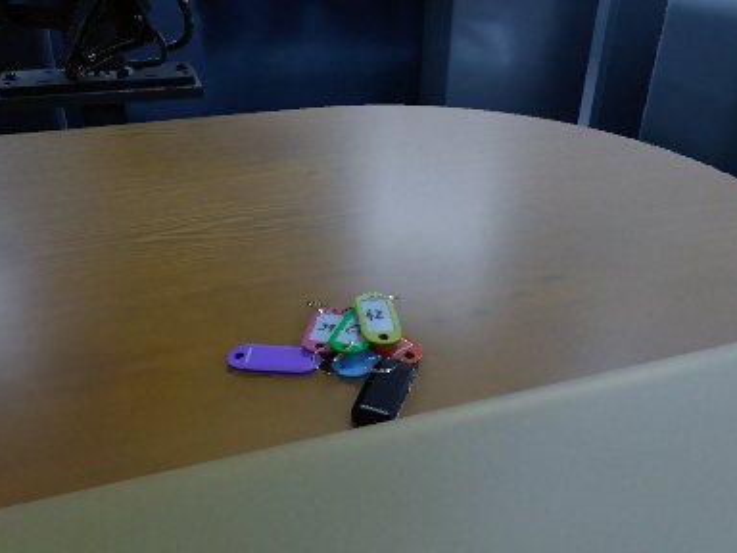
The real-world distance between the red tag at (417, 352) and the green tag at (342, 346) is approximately 4.0 cm.
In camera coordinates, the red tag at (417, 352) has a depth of 38.3 cm.
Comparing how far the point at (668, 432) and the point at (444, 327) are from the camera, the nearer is the point at (668, 432).
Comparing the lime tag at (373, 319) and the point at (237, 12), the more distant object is the point at (237, 12).
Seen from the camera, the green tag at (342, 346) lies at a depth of 38.0 cm.
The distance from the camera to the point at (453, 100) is 210.9 cm.
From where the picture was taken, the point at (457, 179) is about 61.3 cm away.
